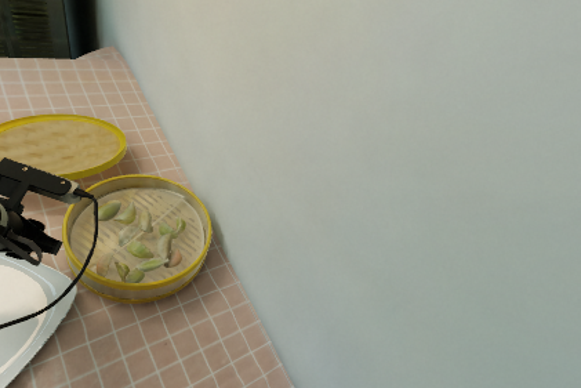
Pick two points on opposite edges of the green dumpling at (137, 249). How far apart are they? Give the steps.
Physical span ≈ 4.9 cm
Edge pixels: (128, 243), (150, 258)
Apparent span = √((150 − 128)² + (258 − 243)²) = 27 px
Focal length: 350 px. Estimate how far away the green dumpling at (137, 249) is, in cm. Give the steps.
Distance = focal length × physical span ÷ apparent span = 350 × 4.9 ÷ 27 = 63.5 cm
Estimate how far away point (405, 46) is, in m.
0.323
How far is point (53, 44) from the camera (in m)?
1.122
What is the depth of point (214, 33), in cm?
58.8
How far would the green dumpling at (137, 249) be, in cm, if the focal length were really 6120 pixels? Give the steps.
Distance = focal length × physical span ÷ apparent span = 6120 × 4.9 ÷ 27 = 1110.7 cm
